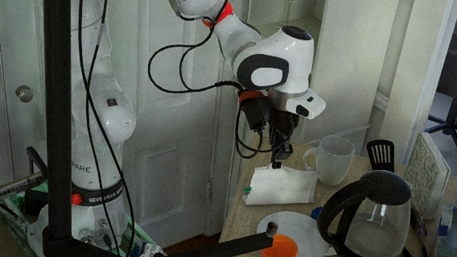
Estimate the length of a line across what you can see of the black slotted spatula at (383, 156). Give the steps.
Real span ≈ 7.5 cm
Endpoints: (369, 156), (394, 156)
Apparent span = 394 - 369 = 25 px
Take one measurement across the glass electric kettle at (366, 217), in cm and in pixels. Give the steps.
Real span ≈ 20.1 cm
Endpoints: (318, 215), (410, 219)
Apparent span = √((410 - 318)² + (219 - 215)²) = 92 px
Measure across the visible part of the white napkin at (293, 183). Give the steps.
Real span ≈ 16.8 cm
Endpoints: (251, 183), (316, 183)
Apparent span = 316 - 251 = 65 px
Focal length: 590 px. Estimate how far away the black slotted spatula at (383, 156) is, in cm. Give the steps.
Depth = focal length · real span / apparent span = 590 · 7.5 / 25 = 177.0 cm
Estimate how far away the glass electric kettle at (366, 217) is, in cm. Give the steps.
Depth = focal length · real span / apparent span = 590 · 20.1 / 92 = 128.9 cm
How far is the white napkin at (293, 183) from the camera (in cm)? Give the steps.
Depth = focal length · real span / apparent span = 590 · 16.8 / 65 = 152.5 cm
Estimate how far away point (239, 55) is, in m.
1.24
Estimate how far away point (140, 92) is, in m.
2.10
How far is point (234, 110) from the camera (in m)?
2.38
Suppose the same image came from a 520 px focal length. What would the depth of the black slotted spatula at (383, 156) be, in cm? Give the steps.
Depth = focal length · real span / apparent span = 520 · 7.5 / 25 = 156.0 cm
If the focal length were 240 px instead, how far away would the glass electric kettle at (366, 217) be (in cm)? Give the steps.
Depth = focal length · real span / apparent span = 240 · 20.1 / 92 = 52.4 cm
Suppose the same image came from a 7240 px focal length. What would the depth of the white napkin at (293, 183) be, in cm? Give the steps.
Depth = focal length · real span / apparent span = 7240 · 16.8 / 65 = 1871.3 cm
